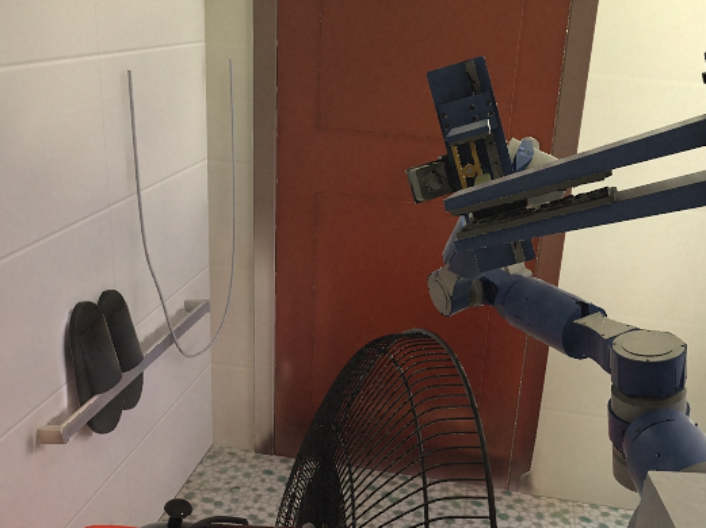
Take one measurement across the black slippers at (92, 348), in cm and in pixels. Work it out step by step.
Actual size ≈ 18.7 cm
Opposite edges: (83, 300), (101, 393)
Size in pixels = √((101 − 83)² + (393 − 300)²) = 95 px
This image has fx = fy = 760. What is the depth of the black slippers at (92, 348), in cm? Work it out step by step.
Depth = focal length × actual size / size in pixels = 760 × 18.7 / 95 = 149.6 cm
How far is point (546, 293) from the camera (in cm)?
88.1
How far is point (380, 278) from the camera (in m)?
2.046
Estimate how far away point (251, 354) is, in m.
2.196
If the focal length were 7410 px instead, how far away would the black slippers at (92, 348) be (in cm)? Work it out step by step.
Depth = focal length × actual size / size in pixels = 7410 × 18.7 / 95 = 1458.6 cm
